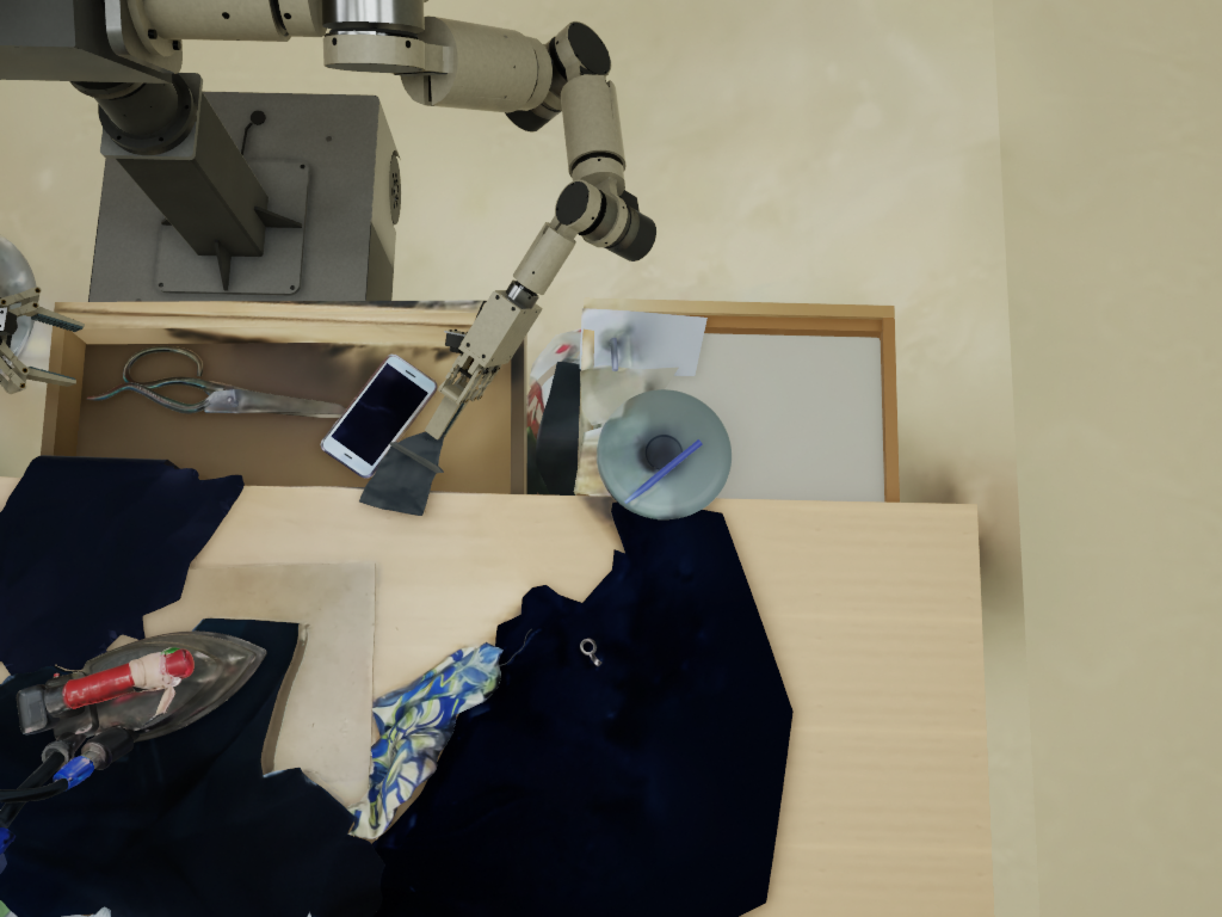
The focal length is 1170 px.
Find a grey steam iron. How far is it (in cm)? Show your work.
Pixel: (116, 678)
Endpoints: (120, 647), (167, 734)
Size in pixels = √((167 - 120)² + (734 - 647)²) = 99 px
Physical size ≈ 11.7 cm
Distance = focal length · physical size / size in pixels = 1170 · 11.7 / 99 = 138.3 cm
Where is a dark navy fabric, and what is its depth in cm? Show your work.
Pixel: (106, 535)
Endpoints: (122, 457), (122, 634)
Size in pixels = 634 - 457 = 177 px
Physical size ≈ 22.3 cm
Distance = focal length · physical size / size in pixels = 1170 · 22.3 / 177 = 147.4 cm
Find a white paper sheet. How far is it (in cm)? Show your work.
Pixel: (646, 345)
Endpoints: (640, 368), (644, 313)
Size in pixels = √((644 - 640)² + (368 - 313)²) = 55 px
Physical size ≈ 7.7 cm
Distance = focal length · physical size / size in pixels = 1170 · 7.7 / 55 = 163.8 cm
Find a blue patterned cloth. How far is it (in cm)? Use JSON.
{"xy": [448, 691], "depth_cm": 140.0}
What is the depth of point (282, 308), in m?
1.553
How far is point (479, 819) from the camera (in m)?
1.334
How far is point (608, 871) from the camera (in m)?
1.335
